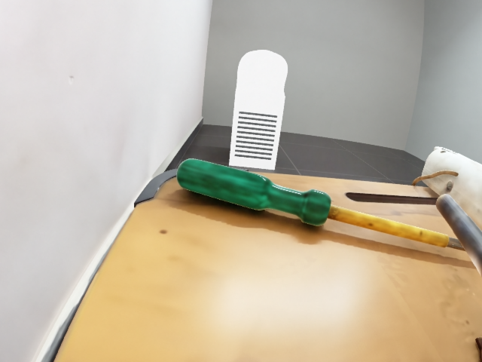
**Width across the green handled screwdriver at [203, 178], please. Tell me briefly.**
About 0.8 inches.

**wondering how long the green handled screwdriver at [203, 178] is
Tell me briefly.**
Estimated 3.9 inches.

**Which one is more in the foreground, the brown wire or the green handled screwdriver at [203, 178]? Tell me briefly.**
The green handled screwdriver.

